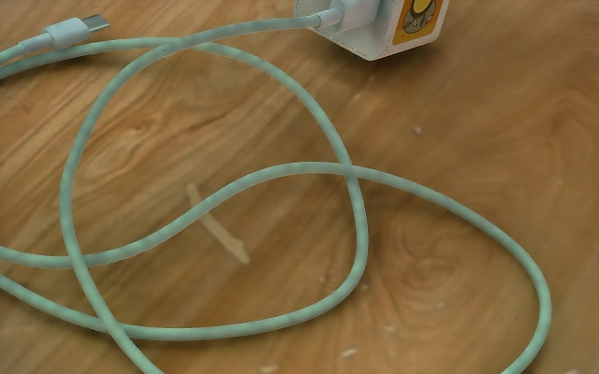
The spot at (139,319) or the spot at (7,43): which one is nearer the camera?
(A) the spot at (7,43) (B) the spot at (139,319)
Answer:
(B)
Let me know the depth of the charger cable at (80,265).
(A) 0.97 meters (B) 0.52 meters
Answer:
(B)
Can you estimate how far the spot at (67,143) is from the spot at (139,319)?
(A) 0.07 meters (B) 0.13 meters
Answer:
(A)
